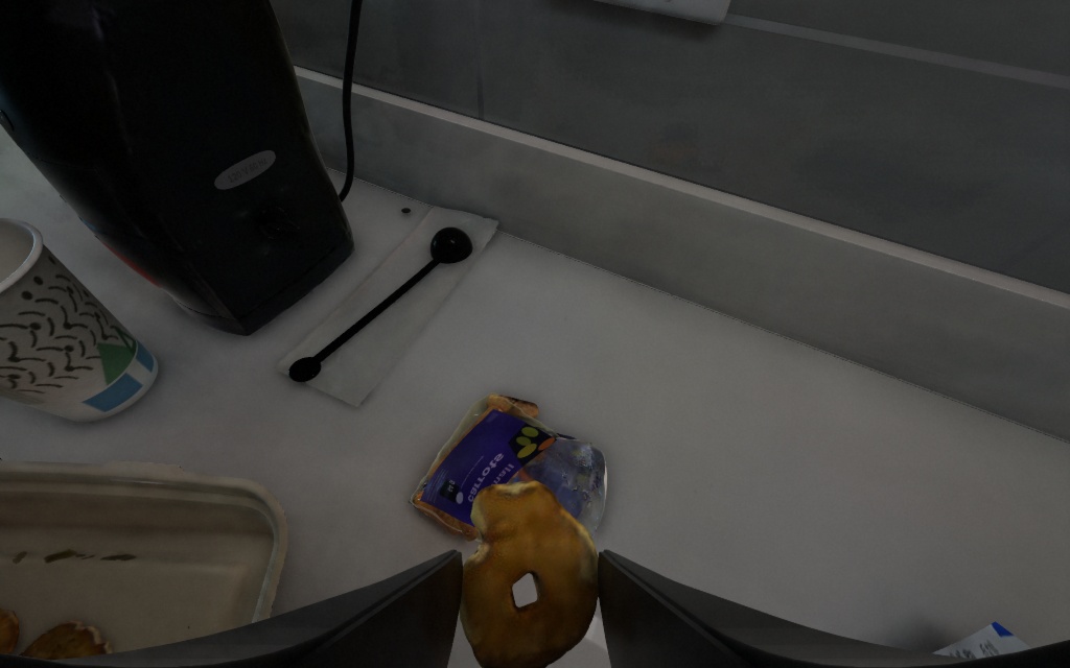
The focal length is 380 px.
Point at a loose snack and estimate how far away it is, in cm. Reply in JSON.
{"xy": [537, 634], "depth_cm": 9.3}
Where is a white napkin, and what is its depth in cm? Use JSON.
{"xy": [350, 368], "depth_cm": 30.3}
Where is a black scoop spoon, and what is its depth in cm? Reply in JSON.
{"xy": [455, 244], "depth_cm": 37.3}
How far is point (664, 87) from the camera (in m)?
0.27
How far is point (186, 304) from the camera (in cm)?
29.9
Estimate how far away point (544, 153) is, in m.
0.33
